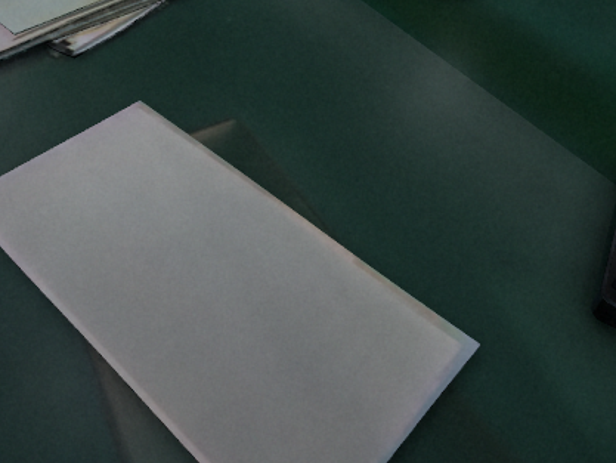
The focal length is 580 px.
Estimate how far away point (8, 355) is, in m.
0.246
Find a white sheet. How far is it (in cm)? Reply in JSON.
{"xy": [244, 354], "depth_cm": 24.5}
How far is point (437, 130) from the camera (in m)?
0.356
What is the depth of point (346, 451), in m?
0.217
